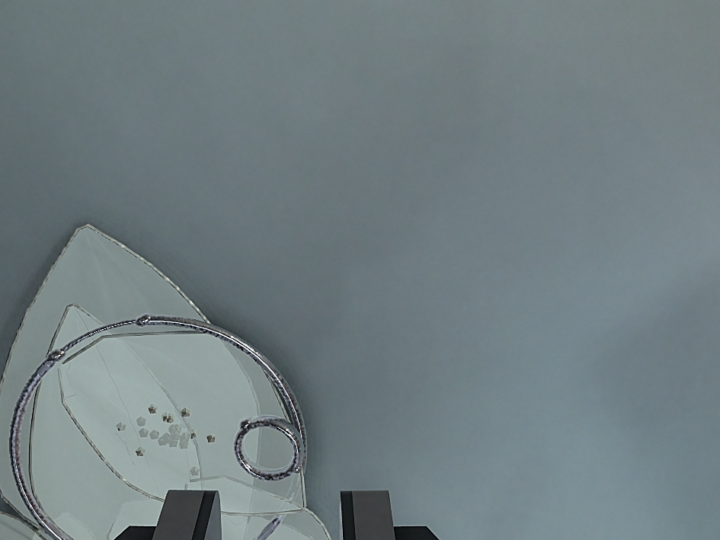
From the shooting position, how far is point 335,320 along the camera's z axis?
0.199m

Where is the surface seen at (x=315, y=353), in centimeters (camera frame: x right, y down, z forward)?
(-0.8, 1.5, 20.1)

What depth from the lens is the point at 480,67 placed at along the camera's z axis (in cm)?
18.5

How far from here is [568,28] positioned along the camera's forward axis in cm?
18.4

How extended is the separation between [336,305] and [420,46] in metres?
0.046

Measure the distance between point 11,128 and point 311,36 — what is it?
0.166ft

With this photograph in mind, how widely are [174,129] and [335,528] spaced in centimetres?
7.9

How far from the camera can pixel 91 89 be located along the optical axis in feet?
0.608

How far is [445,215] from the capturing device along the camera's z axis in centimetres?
19.3

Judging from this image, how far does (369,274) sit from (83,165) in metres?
0.051

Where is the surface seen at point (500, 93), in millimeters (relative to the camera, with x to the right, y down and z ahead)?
(23, -28, 187)

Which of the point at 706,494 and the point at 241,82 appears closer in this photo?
the point at 241,82

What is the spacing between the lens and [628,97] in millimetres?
187

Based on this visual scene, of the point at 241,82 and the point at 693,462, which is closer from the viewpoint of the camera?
the point at 241,82

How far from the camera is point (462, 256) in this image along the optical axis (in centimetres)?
19.6

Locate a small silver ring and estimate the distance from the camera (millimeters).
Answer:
(288,471), 200 millimeters

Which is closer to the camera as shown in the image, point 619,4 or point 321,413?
point 619,4

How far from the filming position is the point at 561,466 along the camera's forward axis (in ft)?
0.685

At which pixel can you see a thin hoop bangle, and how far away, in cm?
[26,491], 20.0 cm
